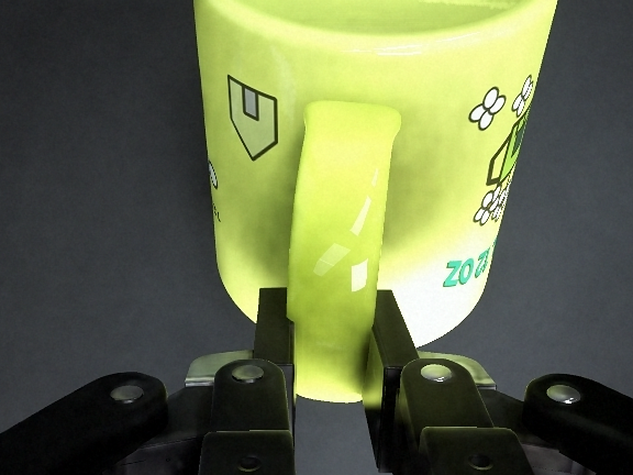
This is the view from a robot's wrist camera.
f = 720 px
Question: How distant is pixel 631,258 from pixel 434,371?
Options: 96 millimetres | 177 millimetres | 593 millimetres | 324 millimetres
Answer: 177 millimetres

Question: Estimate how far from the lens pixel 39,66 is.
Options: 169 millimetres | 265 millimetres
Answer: 265 millimetres

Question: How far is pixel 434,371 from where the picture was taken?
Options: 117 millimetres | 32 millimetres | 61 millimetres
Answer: 117 millimetres

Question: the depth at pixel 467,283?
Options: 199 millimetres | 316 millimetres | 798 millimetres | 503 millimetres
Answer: 199 millimetres

